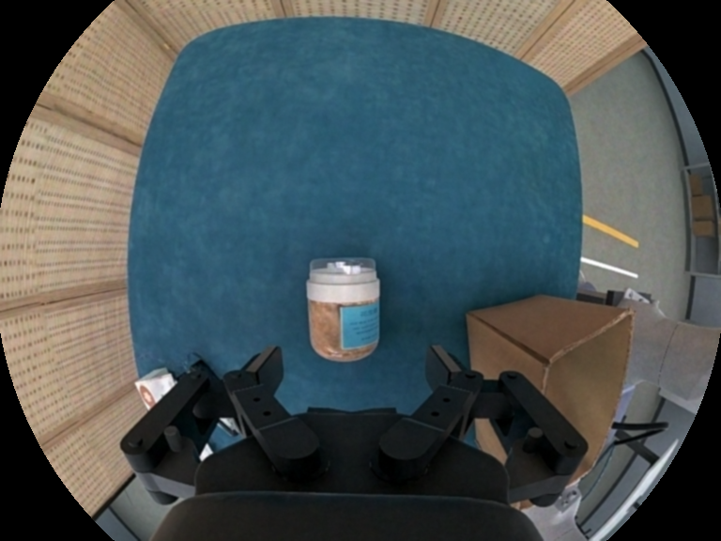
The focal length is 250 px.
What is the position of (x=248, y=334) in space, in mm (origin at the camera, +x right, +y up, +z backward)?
(-142, -81, -290)

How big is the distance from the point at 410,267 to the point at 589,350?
0.821 ft

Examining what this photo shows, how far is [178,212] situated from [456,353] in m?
0.416

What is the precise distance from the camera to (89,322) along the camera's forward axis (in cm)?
51.8

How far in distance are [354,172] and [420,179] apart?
78mm

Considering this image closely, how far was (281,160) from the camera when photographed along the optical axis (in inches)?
10.77

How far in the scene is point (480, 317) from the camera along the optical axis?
0.259 metres

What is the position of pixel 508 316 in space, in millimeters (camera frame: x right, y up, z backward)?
(161, -50, -238)

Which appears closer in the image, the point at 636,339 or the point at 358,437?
the point at 358,437

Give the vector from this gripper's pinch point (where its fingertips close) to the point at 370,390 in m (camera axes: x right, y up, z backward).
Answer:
(0.016, -0.100, -0.153)

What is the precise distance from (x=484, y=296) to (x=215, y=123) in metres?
0.428

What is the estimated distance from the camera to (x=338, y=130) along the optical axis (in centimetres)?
27.2

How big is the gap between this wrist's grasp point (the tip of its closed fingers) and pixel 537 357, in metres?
0.138

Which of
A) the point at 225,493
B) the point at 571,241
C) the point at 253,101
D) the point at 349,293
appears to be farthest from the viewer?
the point at 571,241

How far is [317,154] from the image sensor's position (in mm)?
274

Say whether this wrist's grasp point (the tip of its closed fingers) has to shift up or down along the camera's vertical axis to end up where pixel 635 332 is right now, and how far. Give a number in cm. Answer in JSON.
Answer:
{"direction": "down", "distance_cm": 4.9}

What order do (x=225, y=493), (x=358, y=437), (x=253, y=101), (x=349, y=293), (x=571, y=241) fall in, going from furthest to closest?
(x=571, y=241), (x=253, y=101), (x=349, y=293), (x=358, y=437), (x=225, y=493)

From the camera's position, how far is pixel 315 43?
25.8 centimetres

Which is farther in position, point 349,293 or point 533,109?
point 533,109

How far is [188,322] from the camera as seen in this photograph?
0.943 ft

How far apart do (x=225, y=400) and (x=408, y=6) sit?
0.977 meters

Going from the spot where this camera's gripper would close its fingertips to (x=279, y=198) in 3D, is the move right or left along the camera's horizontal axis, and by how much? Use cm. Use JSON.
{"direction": "left", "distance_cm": 9.2}

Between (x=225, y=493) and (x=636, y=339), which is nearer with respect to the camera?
(x=225, y=493)

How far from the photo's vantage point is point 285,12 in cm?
52.5

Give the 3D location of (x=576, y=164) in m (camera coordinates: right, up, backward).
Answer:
(0.353, 0.172, -0.277)

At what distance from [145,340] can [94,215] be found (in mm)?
625

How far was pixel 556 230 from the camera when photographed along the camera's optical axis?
0.285 m
